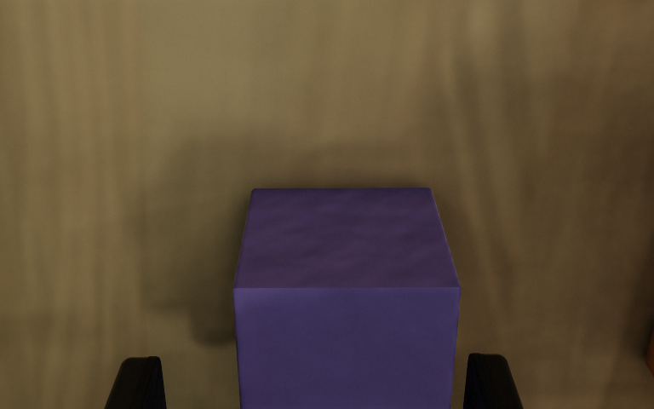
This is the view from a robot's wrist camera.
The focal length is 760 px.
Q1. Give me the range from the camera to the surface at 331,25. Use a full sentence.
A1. The scene depth at the surface at 331,25 is 0.141 m.

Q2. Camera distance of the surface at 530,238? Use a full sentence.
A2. The scene depth at the surface at 530,238 is 0.161 m.

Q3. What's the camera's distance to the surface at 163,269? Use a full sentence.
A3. The surface at 163,269 lies at roughly 0.164 m from the camera.

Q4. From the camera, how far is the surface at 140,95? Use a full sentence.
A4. The surface at 140,95 is at a depth of 0.147 m.

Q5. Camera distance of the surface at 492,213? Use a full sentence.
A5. From the lens, the surface at 492,213 is about 0.159 m away.

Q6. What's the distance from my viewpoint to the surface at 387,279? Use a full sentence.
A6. The z-distance from the camera to the surface at 387,279 is 0.124 m.

